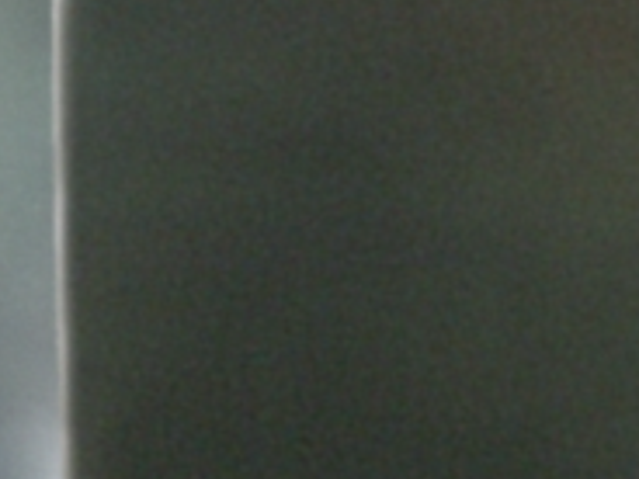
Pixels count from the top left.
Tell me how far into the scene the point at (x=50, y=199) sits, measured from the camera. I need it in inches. Its depth is about 3.5 in.
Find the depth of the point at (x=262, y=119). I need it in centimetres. Its depth is about 5.5 cm.
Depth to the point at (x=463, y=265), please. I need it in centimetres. 5.5 cm or so.
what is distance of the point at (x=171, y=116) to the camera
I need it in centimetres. The point at (x=171, y=116) sits about 5.5 cm away.
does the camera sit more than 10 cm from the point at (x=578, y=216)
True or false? False.
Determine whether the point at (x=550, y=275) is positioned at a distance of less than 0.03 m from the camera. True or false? False.
